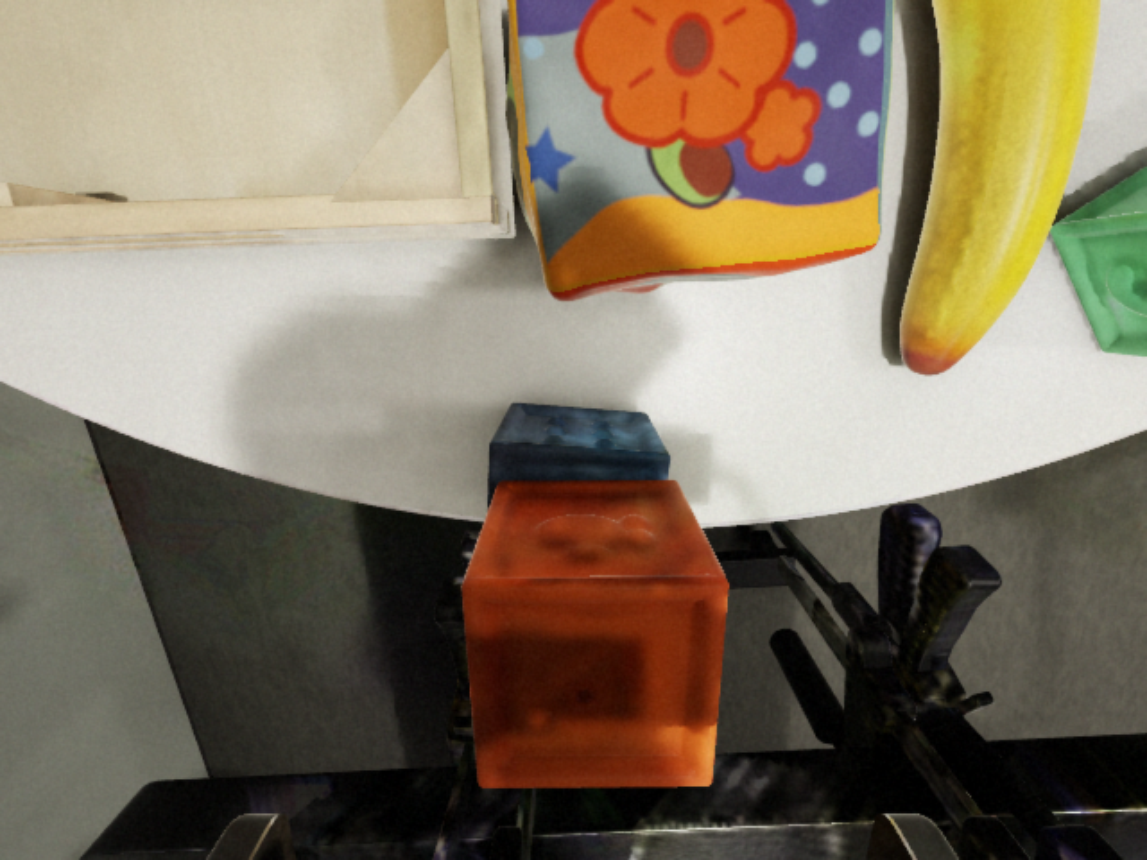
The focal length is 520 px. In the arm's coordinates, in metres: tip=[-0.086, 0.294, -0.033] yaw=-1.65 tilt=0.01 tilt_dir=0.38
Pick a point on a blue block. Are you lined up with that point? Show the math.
Blue block: pixel (552, 450)
Spot straight below the gripper: (580, 679)
Gap right in the image ≈ -0.008 m
Gap up in the image ≈ 0.035 m
Image right, in the arm's axes = (cos(yaw), sin(yaw)) = (cos(-1.65), sin(-1.65)) = (-0.079, -0.997)
Image up, in the arm's axes = (-sin(yaw), cos(yaw)) = (0.997, -0.079)
Move = gap right × image right + gap up × image up = -0.008 × (-0.079, -0.997) + 0.035 × (0.997, -0.079) = (0.036, 0.005) m
Goal = tip + move = (-0.086, 0.294) + (0.036, 0.005) = (-0.050, 0.299) m
Distance to move = √(0.036² + 0.005²) = 0.036 m
Lined up (within 0.02 m)? 0.036 ≥ 0.02, so no
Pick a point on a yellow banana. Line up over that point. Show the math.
Yellow banana: pixel (981, 221)
Spot straight below the gripper: (580, 679)
Gap right in the image ≈ 0.120 m
Gap up in the image ≈ 0.101 m
Image right, in the arm's axes = (cos(yaw), sin(yaw)) = (cos(-1.65), sin(-1.65)) = (-0.079, -0.997)
Image up, in the arm's axes = (-sin(yaw), cos(yaw)) = (0.997, -0.079)
Move = gap right × image right + gap up × image up = 0.120 × (-0.079, -0.997) + 0.101 × (0.997, -0.079) = (0.091, -0.128) m
Goal = tip + move = (-0.086, 0.294) + (0.091, -0.128) = (0.005, 0.166) m
Distance to move = √(0.091² + (-0.128)²) = 0.157 m
Lined up to begin with (within 0.02 m)? 0.157 ≥ 0.02, so no
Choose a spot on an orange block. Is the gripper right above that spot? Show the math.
Orange block: pixel (635, 638)
Spot straight below the gripper: (580, 679)
Gap right in the image ≈ 0.011 m
Gap up in the image ≈ 0.010 m
Image right, in the arm's axes = (cos(yaw), sin(yaw)) = (cos(-1.65), sin(-1.65)) = (-0.079, -0.997)
Image up, in the arm's axes = (-sin(yaw), cos(yaw)) = (0.997, -0.079)
Move = gap right × image right + gap up × image up = 0.011 × (-0.079, -0.997) + 0.010 × (0.997, -0.079) = (0.009, -0.012) m
Goal = tip + move = (-0.086, 0.294) + (0.009, -0.012) = (-0.077, 0.282) m
Distance to move = √(0.009² + (-0.012)²) = 0.015 m
Lined up (within 0.02 m)? 0.015 < 0.02, so yes
